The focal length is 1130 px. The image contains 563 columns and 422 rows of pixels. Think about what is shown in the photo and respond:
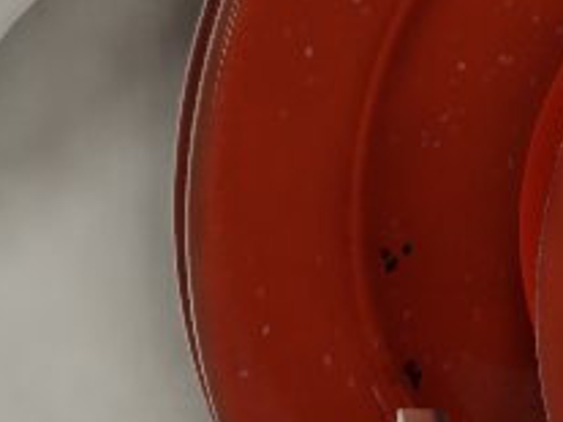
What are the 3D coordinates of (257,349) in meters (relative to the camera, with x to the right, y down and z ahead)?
(-0.005, 0.026, 0.216)

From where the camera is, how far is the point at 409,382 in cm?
25.3

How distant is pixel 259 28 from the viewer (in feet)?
0.660

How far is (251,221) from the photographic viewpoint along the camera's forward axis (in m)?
0.210

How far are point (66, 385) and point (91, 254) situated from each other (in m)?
0.029

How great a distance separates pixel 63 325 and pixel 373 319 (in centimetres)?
6.6

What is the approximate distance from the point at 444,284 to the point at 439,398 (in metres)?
0.028

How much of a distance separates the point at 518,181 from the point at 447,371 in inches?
1.84

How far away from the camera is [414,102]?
241mm

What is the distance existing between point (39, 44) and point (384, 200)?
0.261ft

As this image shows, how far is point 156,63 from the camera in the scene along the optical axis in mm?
232

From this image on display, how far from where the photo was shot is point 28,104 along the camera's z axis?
22.5 centimetres

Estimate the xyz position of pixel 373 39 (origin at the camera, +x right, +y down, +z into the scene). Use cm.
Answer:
(1.8, -3.3, 21.7)

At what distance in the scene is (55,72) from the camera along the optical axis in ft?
0.739

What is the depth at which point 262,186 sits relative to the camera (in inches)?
8.27

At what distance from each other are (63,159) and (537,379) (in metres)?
0.122

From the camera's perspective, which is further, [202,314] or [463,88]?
[463,88]

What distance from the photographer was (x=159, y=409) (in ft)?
0.819

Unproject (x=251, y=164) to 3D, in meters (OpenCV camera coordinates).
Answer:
(-0.006, -0.009, 0.208)

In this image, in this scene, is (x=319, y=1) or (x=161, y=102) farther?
(x=161, y=102)
